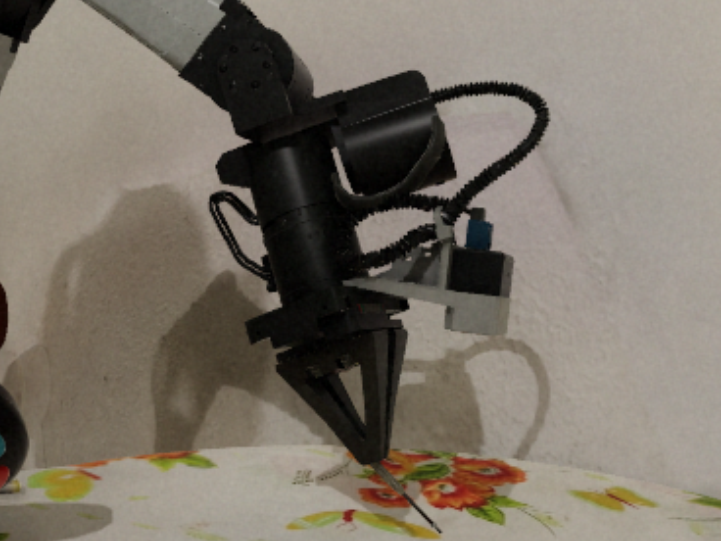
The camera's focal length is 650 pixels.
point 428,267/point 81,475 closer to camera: point 428,267
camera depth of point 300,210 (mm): 381
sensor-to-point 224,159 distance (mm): 403
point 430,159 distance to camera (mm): 364
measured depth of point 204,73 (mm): 382
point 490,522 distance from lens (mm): 441
